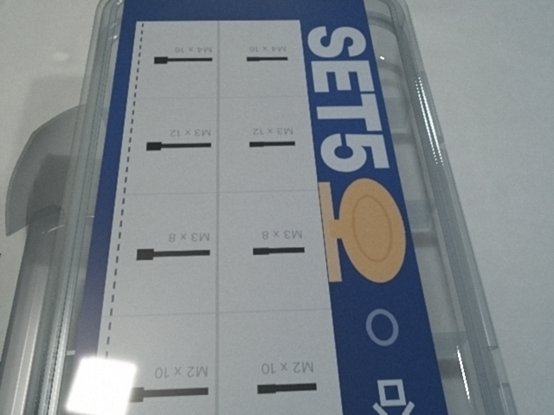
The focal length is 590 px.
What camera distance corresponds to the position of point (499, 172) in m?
0.129

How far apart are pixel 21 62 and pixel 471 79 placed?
0.110 m

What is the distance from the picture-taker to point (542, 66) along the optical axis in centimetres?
14.6

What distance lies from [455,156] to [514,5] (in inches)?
2.22

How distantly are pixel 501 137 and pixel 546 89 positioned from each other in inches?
0.81

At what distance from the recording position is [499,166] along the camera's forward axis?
0.129 metres

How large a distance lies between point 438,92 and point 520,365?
0.066 metres

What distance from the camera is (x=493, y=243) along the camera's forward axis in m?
0.119

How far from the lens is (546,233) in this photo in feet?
0.395

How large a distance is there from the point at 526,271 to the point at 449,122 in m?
0.039

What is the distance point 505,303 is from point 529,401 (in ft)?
0.060

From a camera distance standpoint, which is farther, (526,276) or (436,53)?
(436,53)

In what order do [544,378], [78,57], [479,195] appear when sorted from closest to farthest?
[544,378], [479,195], [78,57]

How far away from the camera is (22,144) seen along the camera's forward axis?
0.433 feet

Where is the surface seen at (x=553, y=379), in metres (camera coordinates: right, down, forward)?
(0.049, 0.030, 0.104)

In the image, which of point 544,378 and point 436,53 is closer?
point 544,378

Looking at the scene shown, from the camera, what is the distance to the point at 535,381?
4.09 inches

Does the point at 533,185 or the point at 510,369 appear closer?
the point at 510,369

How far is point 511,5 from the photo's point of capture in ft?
0.520

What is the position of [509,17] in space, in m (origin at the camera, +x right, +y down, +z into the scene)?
(0.061, -0.050, 0.156)

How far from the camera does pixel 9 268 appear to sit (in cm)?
11.5

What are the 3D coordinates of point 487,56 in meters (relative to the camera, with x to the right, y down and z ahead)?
(0.053, -0.038, 0.148)

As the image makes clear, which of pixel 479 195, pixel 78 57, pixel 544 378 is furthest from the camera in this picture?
pixel 78 57
